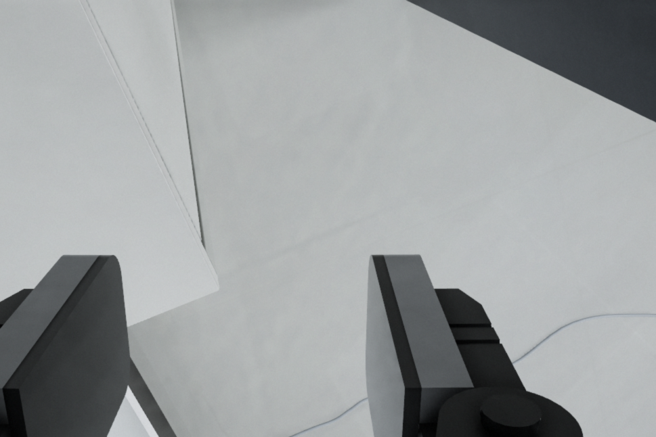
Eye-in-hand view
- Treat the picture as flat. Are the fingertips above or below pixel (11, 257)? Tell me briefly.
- In the picture, the fingertips are below pixel (11, 257).
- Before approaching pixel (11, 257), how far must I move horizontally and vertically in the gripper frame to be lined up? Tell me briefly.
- Go 3.6 inches left and 1.8 inches down.
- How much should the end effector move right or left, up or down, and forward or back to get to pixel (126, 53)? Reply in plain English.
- 2.3 inches left, 0.5 inches up and 7.7 inches forward to reach pixel (126, 53).
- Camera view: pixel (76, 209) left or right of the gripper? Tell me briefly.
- Easy: left.
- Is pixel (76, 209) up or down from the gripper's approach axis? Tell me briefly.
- Shift down.
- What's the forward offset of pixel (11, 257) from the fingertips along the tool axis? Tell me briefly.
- That'd be 5.6 inches.
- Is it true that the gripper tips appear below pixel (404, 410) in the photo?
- No.
